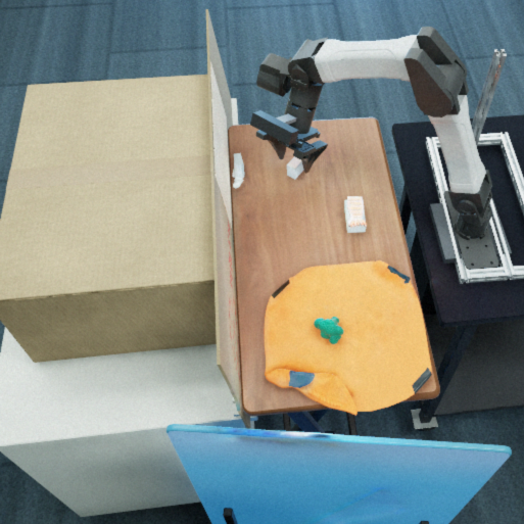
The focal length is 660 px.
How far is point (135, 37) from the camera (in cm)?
283.2
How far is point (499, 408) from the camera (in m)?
1.770
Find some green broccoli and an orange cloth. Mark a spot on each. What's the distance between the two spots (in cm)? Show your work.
Green broccoli: at (333, 329), depth ≈ 114.5 cm
Orange cloth: at (365, 354), depth ≈ 115.8 cm
Offset across the image ≈ 7.4 cm
Depth offset = 115.8 − 114.5 = 1.3 cm
Straight-line distance = √(offset across the image² + depth offset²) = √(7.4² + 1.3²) = 7.5 cm
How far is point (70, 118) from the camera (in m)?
1.288
